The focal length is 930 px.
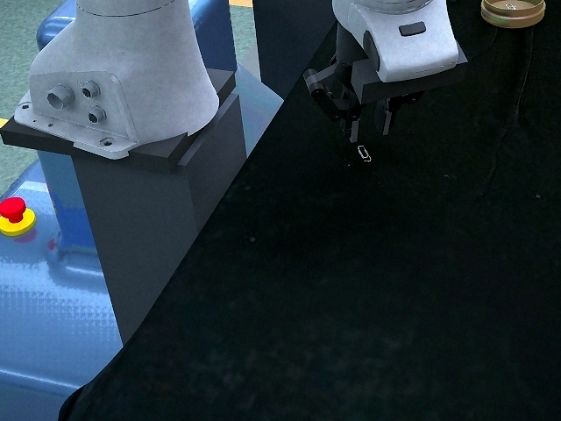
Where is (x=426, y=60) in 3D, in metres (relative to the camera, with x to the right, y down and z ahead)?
(0.114, -0.118, 0.728)

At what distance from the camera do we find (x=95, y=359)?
1.34 metres

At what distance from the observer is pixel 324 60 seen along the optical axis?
108.9 cm

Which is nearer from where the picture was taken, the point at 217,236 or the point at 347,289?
the point at 347,289

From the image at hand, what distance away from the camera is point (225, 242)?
2.787 ft

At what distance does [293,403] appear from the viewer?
700 millimetres

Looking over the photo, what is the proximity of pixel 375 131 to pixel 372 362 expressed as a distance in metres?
0.32

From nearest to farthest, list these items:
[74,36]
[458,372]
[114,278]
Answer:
[458,372] → [74,36] → [114,278]

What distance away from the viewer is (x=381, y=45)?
2.388 ft

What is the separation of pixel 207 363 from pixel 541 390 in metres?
0.26

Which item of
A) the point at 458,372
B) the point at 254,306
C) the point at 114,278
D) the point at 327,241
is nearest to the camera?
the point at 458,372

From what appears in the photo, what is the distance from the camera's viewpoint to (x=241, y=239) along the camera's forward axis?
33.52 inches

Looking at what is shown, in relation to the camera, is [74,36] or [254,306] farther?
[74,36]

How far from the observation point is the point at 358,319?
761 millimetres

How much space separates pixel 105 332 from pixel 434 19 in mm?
796

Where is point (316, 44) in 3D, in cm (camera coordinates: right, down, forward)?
(5.4, -25.1, 140.5)

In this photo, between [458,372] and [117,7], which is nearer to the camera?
[458,372]

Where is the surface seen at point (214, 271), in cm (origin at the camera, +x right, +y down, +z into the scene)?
(-5.8, 5.4, 82.0)

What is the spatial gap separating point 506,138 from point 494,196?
0.10 m

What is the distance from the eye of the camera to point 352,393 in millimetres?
702

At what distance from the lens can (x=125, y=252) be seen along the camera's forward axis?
107.3 centimetres

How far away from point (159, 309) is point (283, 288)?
0.11m

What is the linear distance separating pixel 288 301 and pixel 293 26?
2.331 feet
